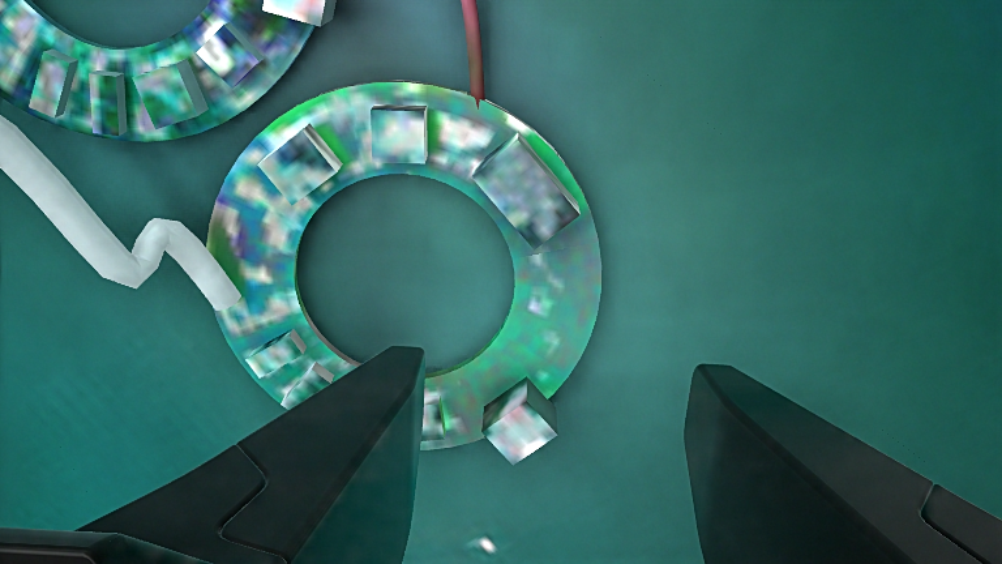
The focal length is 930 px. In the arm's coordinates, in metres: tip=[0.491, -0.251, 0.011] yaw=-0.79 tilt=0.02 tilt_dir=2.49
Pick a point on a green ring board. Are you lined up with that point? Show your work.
Green ring board: at (325, 157)
Spot straight below the gripper: (549, 301)
Gap right in the picture ≈ -0.033 m
Gap up in the picture ≈ 0.021 m
Picture right, in the arm's axes = (cos(yaw), sin(yaw)) = (cos(-0.79), sin(-0.79)) = (0.704, -0.710)
Picture up, in the arm's axes = (-sin(yaw), cos(yaw)) = (0.710, 0.704)
Move = gap right * picture right + gap up * picture up = -0.033 * (0.704, -0.710) + 0.021 * (0.710, 0.704) = (-0.008, 0.038) m
New position = tip + move = (0.491, -0.251) + (-0.008, 0.038) = (0.483, -0.213) m
Distance to move = sqrt((-0.008)^2 + 0.038^2) = 0.039 m
Lined up (within 0.02 m)? 0.039 >= 0.02, so no
